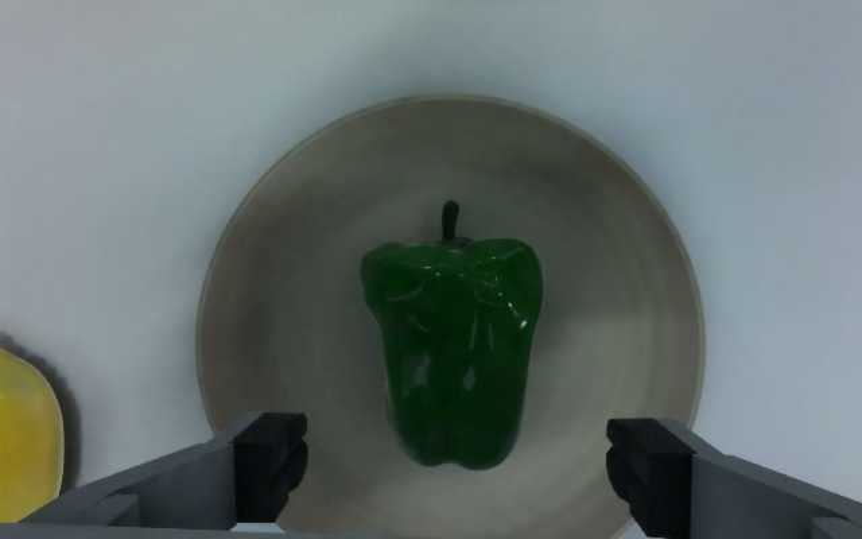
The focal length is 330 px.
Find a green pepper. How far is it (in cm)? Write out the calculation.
Pixel: (443, 391)
Opposite edges: (441, 220), (487, 468)
Apparent size = sqrt((487 - 441)^2 + (468 - 220)^2) = 252 px
Physical size ≈ 9.3 cm
Depth = focal length * physical size / apparent size = 330 * 9.3 / 252 = 12.2 cm
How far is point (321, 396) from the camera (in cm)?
17.4
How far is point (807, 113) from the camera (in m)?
0.159
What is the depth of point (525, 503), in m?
0.169
